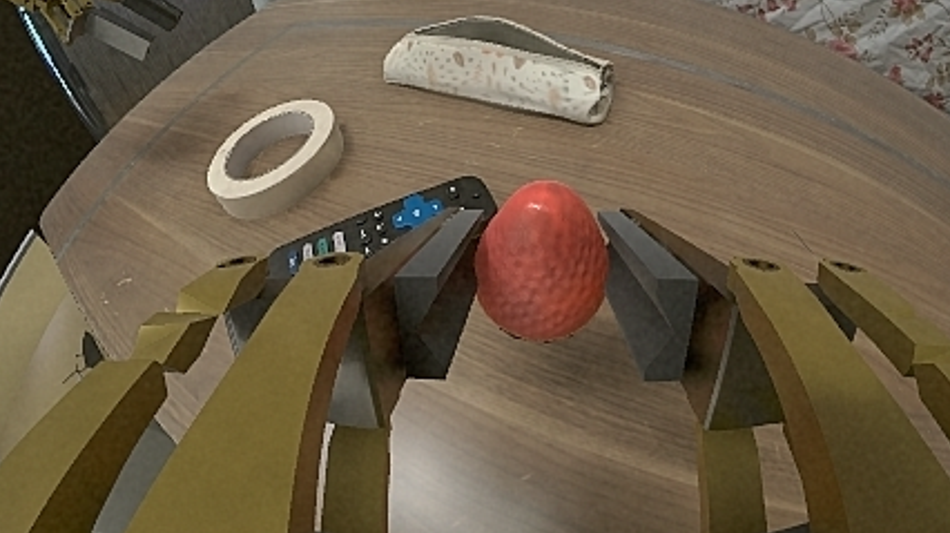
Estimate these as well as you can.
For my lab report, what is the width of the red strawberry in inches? 1.5in
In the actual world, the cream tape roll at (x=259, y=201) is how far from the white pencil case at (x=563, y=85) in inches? 9.1in
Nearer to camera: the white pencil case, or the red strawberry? The red strawberry
